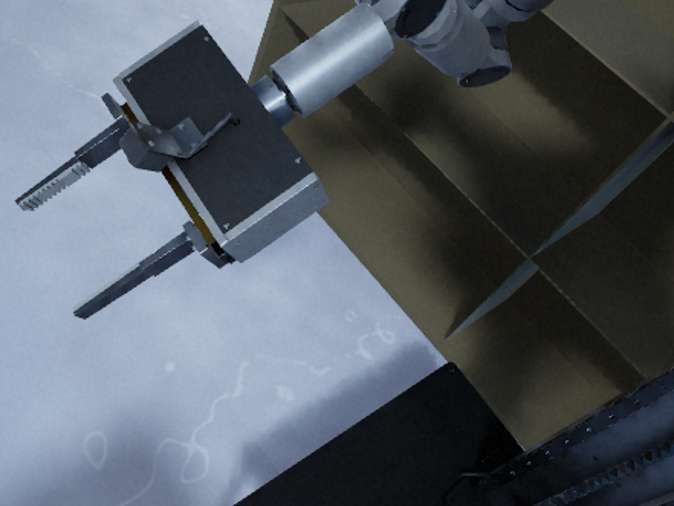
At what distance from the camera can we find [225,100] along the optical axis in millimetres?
402

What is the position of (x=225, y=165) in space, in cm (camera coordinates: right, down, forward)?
(-7.4, -5.8, 38.8)

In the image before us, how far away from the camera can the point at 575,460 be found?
2.560 feet

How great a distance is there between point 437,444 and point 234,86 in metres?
0.74

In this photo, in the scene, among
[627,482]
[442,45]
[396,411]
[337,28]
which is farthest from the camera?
[396,411]

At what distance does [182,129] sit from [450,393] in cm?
77.9

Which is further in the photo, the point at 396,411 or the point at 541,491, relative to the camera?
the point at 396,411

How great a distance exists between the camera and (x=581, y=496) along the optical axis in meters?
0.75

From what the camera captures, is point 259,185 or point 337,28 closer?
point 259,185

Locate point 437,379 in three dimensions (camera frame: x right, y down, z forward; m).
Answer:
(0.180, 0.227, 1.040)

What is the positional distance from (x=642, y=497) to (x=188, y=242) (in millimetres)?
660

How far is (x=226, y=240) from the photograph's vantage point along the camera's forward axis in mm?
372

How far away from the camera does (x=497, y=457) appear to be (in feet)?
3.17

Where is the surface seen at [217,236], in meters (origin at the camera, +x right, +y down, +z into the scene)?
(-0.077, -0.011, 0.374)

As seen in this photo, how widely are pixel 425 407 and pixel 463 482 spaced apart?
13.4cm

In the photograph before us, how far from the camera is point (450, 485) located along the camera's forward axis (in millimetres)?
921

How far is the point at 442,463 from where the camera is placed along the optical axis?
0.94 metres

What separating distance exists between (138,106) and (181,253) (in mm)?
110

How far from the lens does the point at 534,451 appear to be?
0.80 meters

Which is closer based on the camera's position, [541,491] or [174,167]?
[174,167]

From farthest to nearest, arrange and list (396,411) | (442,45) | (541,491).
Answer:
(396,411) → (541,491) → (442,45)

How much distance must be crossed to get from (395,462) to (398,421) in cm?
7.0

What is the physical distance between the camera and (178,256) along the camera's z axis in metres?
0.40
